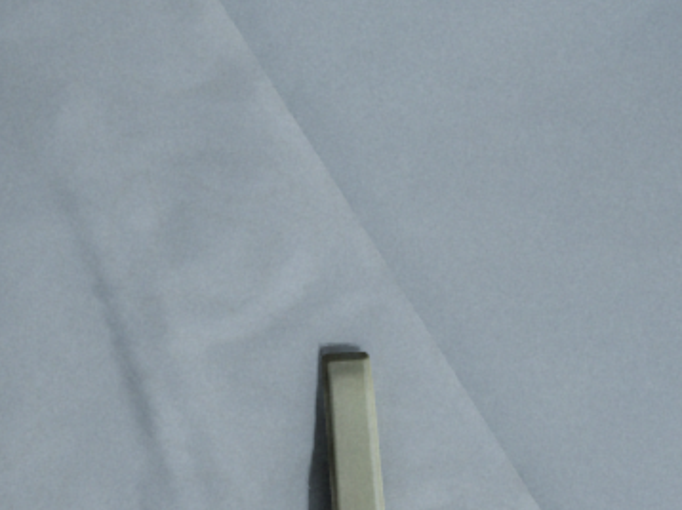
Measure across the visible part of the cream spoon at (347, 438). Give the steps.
True span ≈ 1.2 cm
Edges: (328, 440), (378, 436)
Apparent span = √((378 - 328)² + (440 - 436)²) = 50 px
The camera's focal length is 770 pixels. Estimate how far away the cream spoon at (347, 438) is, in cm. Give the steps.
Depth = focal length · true span / apparent span = 770 · 1.2 / 50 = 18.5 cm
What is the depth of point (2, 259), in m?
0.17
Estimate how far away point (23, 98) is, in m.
0.16
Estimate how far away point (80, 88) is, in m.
0.16
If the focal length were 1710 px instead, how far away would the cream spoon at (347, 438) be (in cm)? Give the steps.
Depth = focal length · true span / apparent span = 1710 · 1.2 / 50 = 41.0 cm
